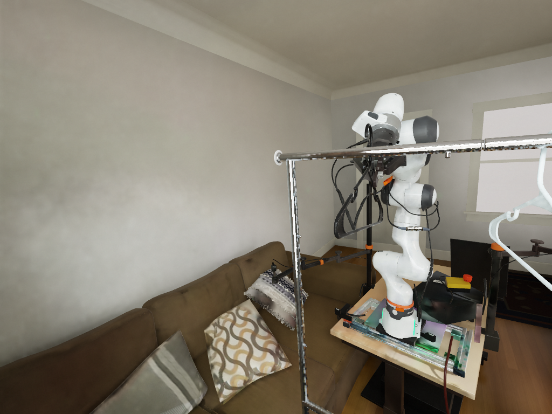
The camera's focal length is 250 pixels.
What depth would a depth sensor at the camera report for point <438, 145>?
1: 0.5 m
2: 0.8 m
1: 0.5 m
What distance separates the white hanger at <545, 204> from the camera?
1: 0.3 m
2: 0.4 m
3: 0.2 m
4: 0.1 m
2: 0.4 m
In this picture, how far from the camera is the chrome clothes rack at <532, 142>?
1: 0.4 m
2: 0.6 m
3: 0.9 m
1: 0.4 m
